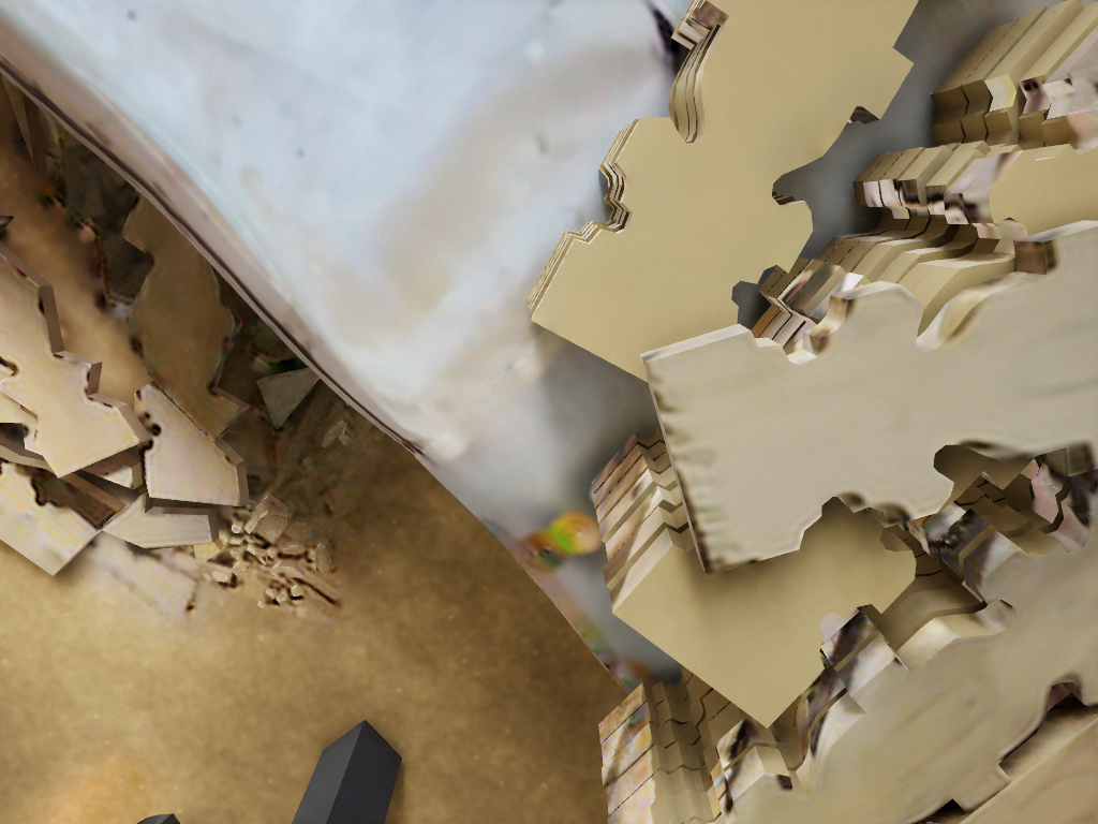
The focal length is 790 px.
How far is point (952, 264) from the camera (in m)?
0.225
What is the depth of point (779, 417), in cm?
21.2
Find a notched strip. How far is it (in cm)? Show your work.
Pixel: (729, 391)
Edges: (867, 284), (933, 513)
Apparent size = sqrt((933 - 867)^2 + (513 - 284)^2) = 238 px
Real size ≈ 6.7 cm
Distance = focal length * real size / apparent size = 790 * 6.7 / 238 = 22.2 cm
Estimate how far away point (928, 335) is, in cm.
21.7
